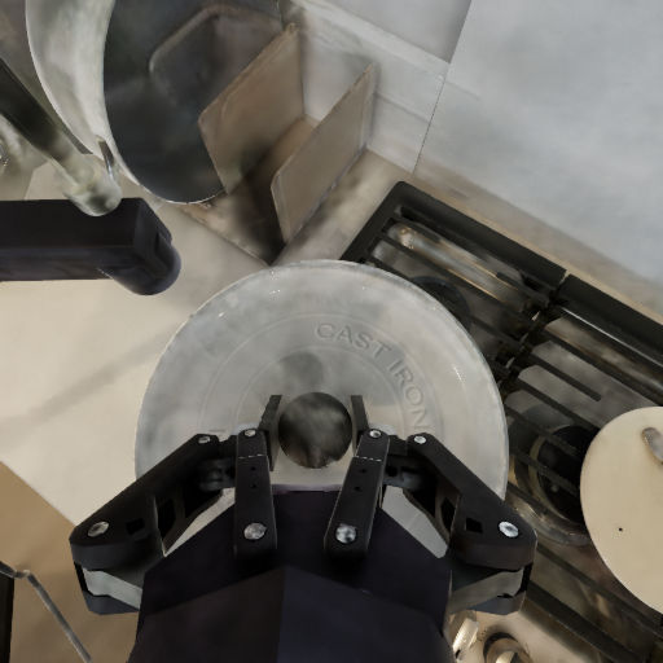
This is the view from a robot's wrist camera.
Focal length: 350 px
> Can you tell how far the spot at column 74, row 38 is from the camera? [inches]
Looks like 11.1 in.
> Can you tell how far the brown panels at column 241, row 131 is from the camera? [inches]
Looks like 17.8 in.
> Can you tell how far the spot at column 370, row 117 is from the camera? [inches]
Looks like 19.0 in.
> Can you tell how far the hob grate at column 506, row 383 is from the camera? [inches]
Looks like 16.0 in.
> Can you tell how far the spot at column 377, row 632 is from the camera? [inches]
Looks like 2.4 in.
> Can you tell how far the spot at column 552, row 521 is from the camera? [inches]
Looks like 16.2 in.
